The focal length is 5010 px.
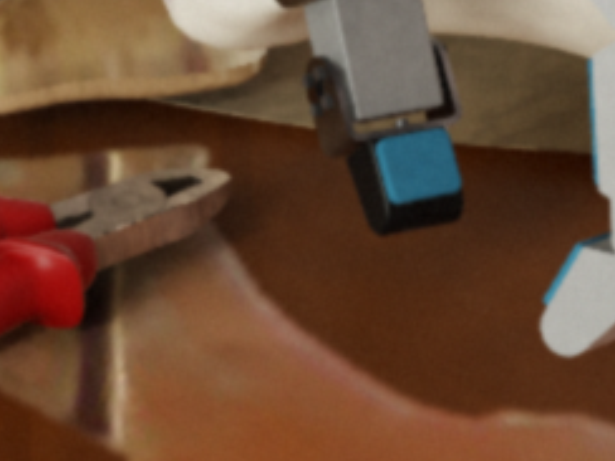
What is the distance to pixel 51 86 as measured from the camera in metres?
1.447

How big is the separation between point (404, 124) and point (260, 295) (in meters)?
0.064

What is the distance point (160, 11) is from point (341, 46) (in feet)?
0.426

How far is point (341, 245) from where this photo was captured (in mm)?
1396

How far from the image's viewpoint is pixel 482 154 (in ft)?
4.730

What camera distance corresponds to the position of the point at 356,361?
1.341 m

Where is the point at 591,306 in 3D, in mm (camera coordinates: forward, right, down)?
(1213, 69, 18)

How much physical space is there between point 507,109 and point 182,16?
0.100m

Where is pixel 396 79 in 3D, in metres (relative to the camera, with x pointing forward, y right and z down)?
(1.355, 0.024, -0.041)

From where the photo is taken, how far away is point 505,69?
1.475 metres

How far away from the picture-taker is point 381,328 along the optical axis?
4.449 feet

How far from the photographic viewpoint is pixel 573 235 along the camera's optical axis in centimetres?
139.9

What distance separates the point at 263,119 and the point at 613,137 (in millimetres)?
270

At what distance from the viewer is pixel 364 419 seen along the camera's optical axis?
1.315m

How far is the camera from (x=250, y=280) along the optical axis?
1.380 metres

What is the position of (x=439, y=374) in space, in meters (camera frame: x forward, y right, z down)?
(1.335, 0.035, 0.038)

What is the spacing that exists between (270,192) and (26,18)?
9.7cm
